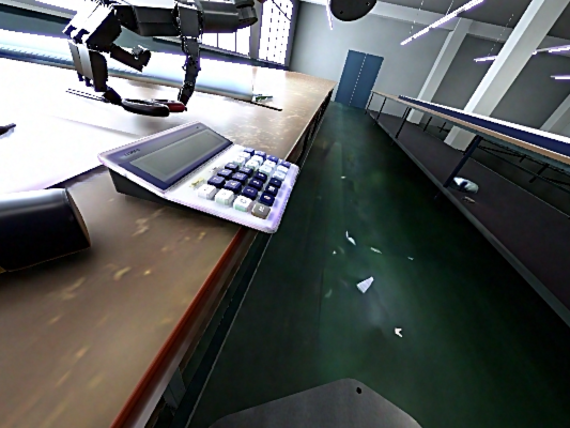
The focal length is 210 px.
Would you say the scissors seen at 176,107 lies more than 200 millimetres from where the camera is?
yes
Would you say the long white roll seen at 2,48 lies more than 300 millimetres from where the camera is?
yes
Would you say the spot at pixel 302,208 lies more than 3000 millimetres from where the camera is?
no
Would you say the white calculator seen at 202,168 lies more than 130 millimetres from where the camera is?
yes
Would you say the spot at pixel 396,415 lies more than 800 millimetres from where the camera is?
no
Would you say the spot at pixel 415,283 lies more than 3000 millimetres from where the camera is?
no
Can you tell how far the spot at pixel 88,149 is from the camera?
244 millimetres
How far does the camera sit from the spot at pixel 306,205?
1890 millimetres
